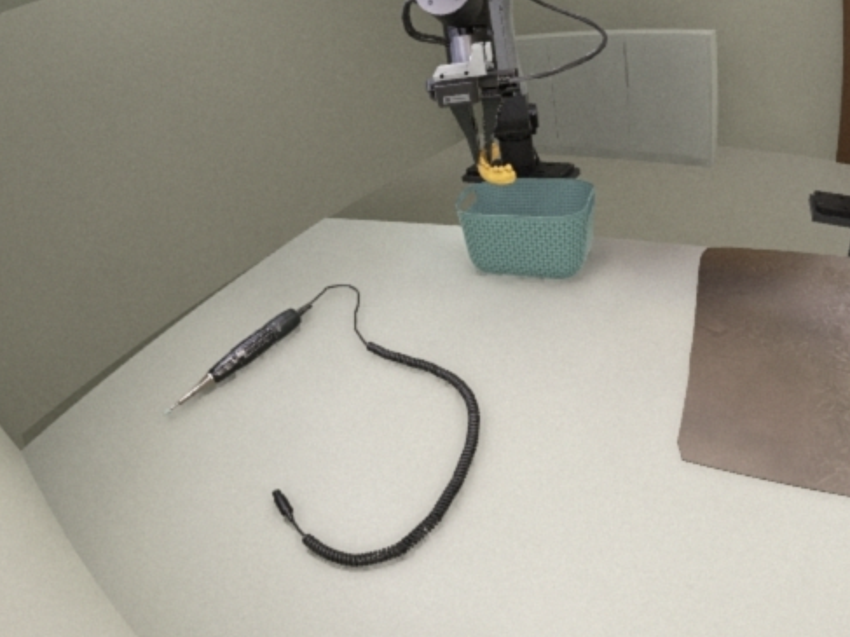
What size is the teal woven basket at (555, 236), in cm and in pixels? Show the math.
True size: about 15.3 cm
Edge pixels: (462, 228), (592, 228)
Apparent size = 592 - 462 = 130 px
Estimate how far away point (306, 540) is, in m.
0.297
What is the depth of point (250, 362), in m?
0.509
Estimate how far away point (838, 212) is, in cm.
53.4
